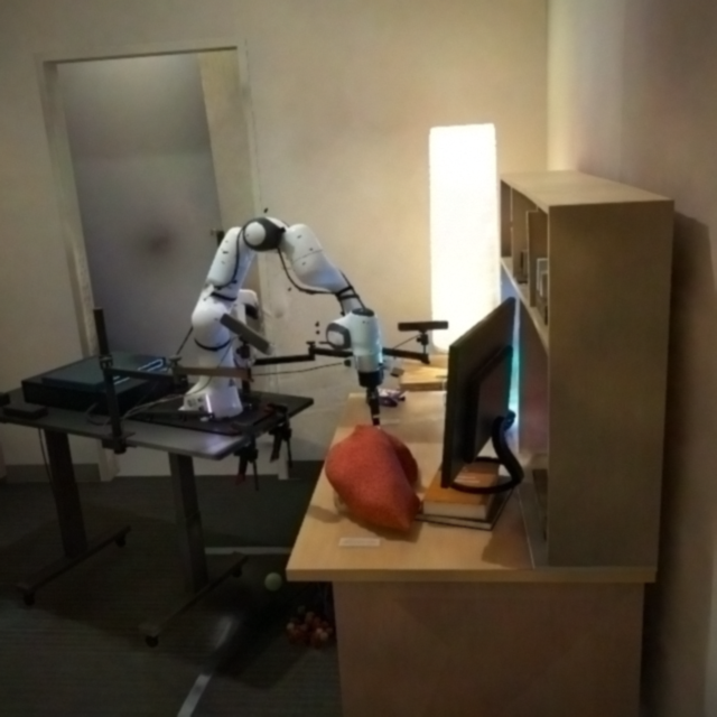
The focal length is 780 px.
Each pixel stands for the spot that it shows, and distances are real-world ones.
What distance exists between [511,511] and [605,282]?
695 mm

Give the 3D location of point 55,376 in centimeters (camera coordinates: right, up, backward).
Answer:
(-107.4, -6.5, -276.0)

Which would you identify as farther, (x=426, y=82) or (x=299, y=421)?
(x=299, y=421)

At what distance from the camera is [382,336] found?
3.722 m

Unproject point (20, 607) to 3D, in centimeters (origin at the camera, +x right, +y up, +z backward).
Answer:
(-129.9, -95.9, -299.6)

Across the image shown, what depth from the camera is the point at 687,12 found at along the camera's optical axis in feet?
4.777

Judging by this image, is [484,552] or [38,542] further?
[38,542]

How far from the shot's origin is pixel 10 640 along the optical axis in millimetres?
2798

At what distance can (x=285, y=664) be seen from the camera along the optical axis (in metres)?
2.572

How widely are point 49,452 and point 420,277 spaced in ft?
5.794

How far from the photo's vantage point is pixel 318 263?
2.367m

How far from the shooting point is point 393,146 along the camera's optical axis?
11.389ft

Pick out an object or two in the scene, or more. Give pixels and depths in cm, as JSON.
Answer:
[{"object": "monitor", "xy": [489, 356], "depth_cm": 189.9}, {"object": "orange book", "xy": [459, 508], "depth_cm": 186.1}]

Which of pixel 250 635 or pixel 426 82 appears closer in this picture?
pixel 250 635

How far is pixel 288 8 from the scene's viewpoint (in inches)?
132.24

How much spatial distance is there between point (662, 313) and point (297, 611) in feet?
6.201

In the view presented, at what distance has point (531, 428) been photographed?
2220 mm

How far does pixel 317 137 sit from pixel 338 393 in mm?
1215
